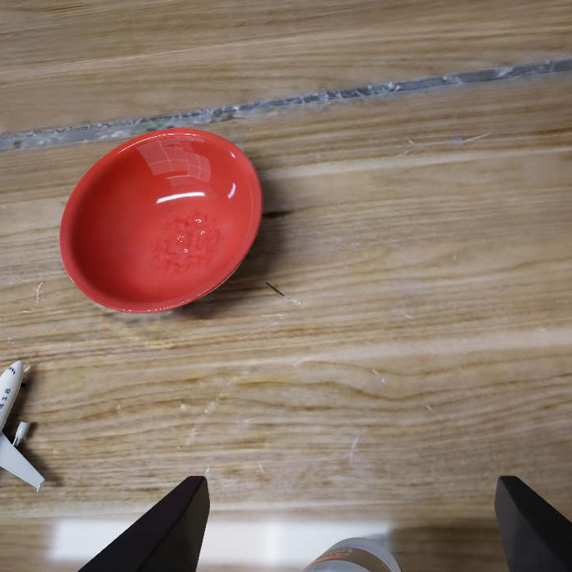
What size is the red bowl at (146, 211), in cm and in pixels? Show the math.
Real size ≈ 16.6 cm
Edges: (64, 268), (257, 172)
Apparent size = √((257 − 64)² + (268 − 172)²) = 216 px
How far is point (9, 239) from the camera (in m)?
0.454
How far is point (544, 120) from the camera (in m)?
0.435
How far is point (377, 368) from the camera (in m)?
0.373
